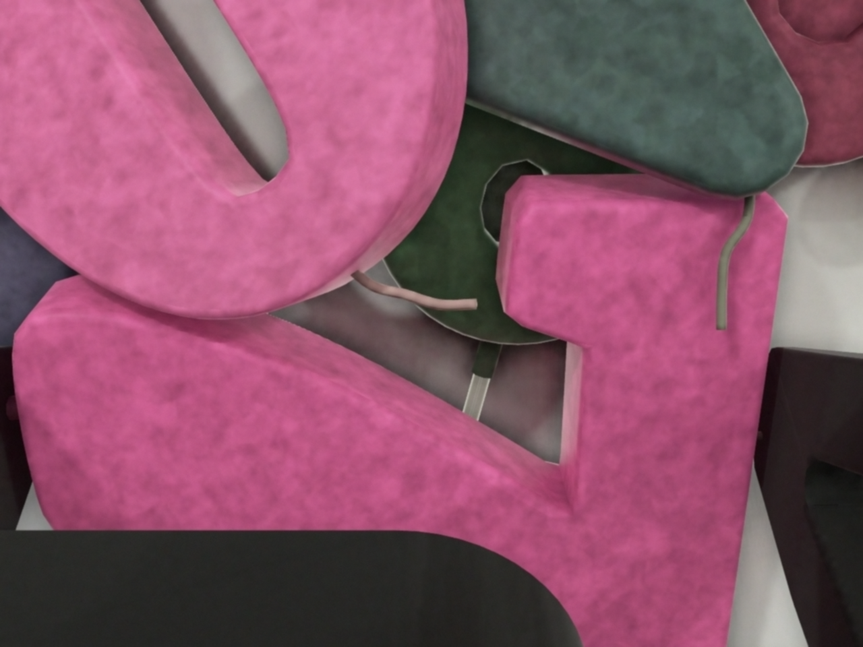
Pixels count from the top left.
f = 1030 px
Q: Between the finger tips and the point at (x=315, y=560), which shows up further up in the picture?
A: The finger tips
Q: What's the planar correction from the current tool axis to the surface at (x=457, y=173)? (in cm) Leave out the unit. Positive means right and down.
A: (0.7, -2.4)
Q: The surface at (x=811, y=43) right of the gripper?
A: Yep
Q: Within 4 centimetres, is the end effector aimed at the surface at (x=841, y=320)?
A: Nope
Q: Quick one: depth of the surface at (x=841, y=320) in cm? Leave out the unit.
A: 12.2
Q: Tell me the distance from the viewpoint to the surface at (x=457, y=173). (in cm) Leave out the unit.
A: 10.7
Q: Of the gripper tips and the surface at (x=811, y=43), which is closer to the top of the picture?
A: The surface at (x=811, y=43)
